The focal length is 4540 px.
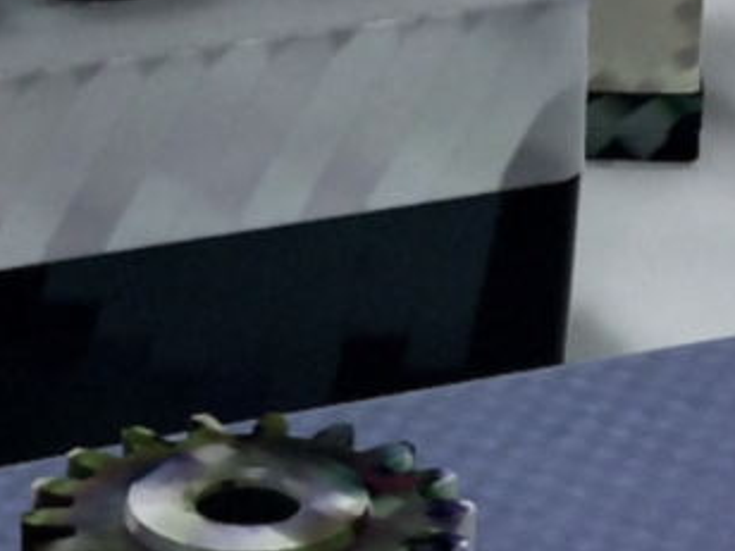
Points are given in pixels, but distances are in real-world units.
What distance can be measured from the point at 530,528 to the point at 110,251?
11.8 centimetres

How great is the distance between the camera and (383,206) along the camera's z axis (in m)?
0.665

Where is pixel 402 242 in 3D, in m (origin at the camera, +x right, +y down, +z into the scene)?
(0.005, -0.005, 0.669)

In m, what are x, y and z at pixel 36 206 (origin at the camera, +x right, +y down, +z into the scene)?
(-0.047, -0.010, 0.642)

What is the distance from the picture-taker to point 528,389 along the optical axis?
0.592 meters

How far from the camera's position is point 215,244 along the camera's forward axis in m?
0.657

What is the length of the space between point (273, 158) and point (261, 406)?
40mm

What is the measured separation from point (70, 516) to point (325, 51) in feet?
0.538

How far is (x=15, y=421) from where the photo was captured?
656mm

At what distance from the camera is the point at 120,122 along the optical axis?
0.643m

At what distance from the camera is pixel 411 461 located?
51.8 cm

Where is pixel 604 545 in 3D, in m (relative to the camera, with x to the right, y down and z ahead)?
(0.029, 0.033, 0.549)

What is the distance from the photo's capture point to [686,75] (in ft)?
2.510

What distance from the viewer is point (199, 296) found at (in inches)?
25.96

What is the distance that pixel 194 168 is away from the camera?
0.650 meters
